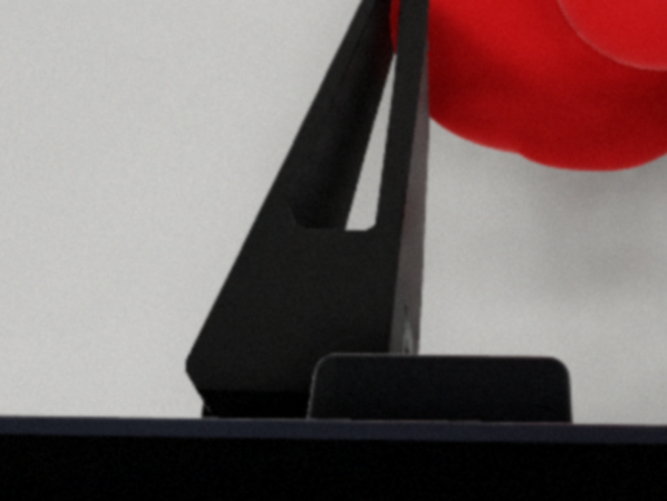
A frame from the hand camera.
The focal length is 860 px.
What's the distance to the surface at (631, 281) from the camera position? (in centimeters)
approx. 14.8 cm
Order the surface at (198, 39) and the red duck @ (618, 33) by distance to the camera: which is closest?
the red duck @ (618, 33)
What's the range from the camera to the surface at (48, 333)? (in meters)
approx. 0.171 m
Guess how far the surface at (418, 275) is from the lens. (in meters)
approx. 0.097 m
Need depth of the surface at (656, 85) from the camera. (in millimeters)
approx. 103 mm
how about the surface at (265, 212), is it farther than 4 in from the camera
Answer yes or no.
no
